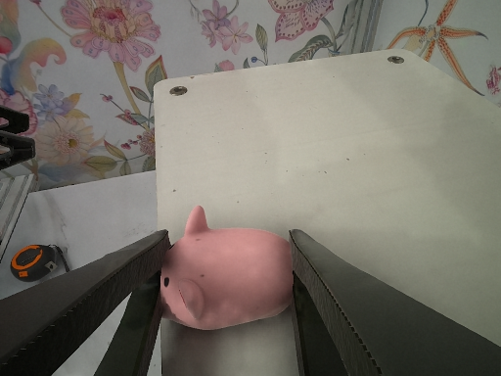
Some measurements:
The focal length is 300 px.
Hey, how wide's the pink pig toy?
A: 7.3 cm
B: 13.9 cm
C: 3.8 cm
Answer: C
